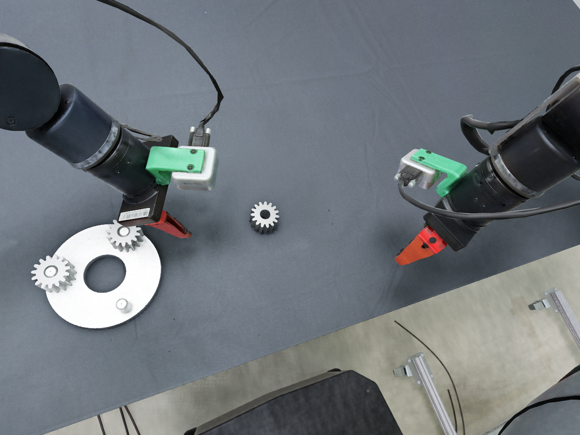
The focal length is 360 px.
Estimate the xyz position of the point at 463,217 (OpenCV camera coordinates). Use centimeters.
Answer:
(14.2, 0.0, 29.6)

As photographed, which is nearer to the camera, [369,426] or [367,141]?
[367,141]

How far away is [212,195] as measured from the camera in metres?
0.55

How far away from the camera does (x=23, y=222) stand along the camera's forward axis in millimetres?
483

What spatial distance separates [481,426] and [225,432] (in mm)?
1024

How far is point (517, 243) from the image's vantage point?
0.63 meters

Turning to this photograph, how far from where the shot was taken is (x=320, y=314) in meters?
0.51

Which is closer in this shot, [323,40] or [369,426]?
[323,40]

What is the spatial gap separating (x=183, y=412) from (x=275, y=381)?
1.051ft

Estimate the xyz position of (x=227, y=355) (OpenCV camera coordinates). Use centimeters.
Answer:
(-8.1, 17.7, 46.8)

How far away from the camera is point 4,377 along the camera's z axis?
41.2cm

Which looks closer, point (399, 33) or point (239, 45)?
point (239, 45)

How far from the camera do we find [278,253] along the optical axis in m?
0.54

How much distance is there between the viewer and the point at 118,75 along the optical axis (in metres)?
0.60

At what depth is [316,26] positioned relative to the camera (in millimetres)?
748

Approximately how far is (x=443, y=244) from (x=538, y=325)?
1.58 m

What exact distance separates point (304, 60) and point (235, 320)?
0.50 meters
